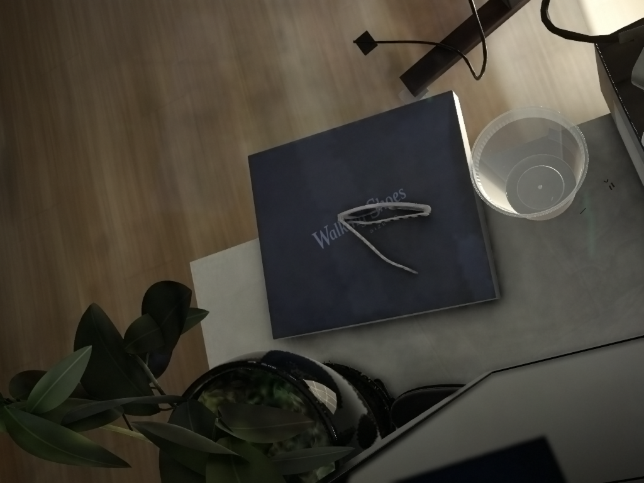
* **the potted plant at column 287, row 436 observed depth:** 0.6 m
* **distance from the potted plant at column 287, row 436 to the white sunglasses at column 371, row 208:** 0.3 m
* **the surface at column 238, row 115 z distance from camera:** 1.7 m
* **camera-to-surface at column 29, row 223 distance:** 2.0 m
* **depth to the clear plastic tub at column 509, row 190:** 0.8 m
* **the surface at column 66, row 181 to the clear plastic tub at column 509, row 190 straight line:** 1.6 m
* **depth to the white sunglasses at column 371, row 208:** 0.8 m
